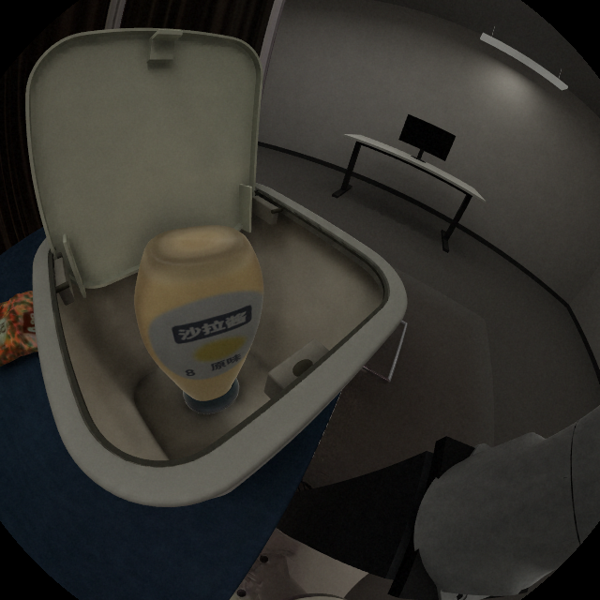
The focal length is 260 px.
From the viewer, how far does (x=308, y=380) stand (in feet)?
0.214

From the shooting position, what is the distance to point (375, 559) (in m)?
0.148

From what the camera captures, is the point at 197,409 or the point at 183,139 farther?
the point at 197,409

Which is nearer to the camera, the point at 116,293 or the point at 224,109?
the point at 224,109

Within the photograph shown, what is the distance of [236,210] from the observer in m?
0.152

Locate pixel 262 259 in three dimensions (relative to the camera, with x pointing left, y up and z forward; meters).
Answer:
(0.027, 0.030, 0.184)

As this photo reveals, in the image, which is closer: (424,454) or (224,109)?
(224,109)

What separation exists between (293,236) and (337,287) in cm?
4.1

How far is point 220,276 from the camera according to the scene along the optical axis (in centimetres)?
10.8

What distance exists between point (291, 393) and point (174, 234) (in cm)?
8.9

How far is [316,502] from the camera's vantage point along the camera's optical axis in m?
0.424

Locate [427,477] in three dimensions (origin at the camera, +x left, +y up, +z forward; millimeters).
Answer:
(-128, -178, 192)

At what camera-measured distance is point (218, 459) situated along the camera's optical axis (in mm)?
45

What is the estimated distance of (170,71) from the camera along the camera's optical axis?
74 mm

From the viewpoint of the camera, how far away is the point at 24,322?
0.558 ft

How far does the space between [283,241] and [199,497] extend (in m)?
0.146

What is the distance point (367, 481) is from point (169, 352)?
33.2 cm
